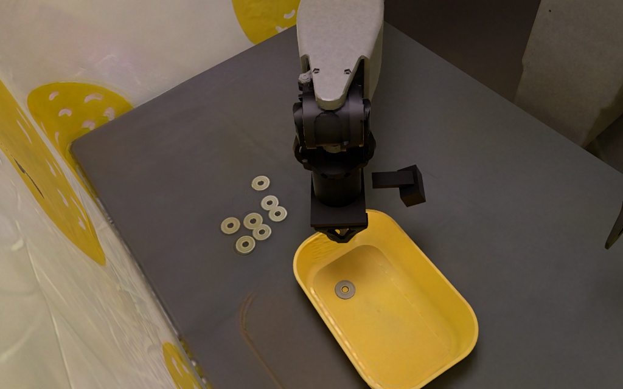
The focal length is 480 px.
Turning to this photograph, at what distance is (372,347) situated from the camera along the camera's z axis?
2.139ft

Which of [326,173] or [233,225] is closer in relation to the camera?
[326,173]

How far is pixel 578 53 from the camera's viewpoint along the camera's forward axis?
83.4cm

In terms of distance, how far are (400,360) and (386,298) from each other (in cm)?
8.9

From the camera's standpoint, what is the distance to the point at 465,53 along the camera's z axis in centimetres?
213.3

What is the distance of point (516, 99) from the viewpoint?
100.1 cm

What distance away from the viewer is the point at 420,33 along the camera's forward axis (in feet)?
7.35

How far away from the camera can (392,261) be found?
72.5 cm

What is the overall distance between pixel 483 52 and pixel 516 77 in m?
0.20

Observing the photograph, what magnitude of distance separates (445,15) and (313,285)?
1985mm

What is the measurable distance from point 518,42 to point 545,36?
1431 mm

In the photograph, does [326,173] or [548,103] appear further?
[548,103]

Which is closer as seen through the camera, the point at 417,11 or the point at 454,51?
the point at 454,51

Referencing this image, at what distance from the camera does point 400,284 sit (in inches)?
27.68

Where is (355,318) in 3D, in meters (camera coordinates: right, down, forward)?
(0.062, 0.175, 0.679)

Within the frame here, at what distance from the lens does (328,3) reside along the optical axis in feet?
1.65

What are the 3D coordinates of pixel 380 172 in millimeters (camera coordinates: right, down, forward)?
(83, -26, 576)
